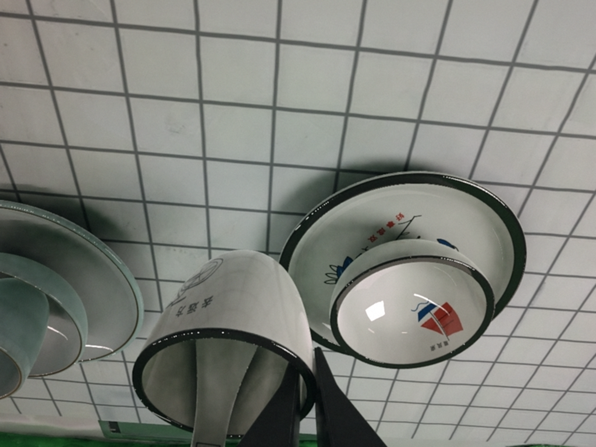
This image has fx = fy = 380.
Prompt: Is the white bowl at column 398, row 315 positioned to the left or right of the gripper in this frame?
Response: Should be right.

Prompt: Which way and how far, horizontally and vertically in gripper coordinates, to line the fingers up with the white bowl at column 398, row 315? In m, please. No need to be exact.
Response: Move the gripper 0.08m to the right and 0.04m down.

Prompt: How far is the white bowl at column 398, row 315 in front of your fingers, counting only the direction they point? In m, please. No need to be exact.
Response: It's 0.13m.

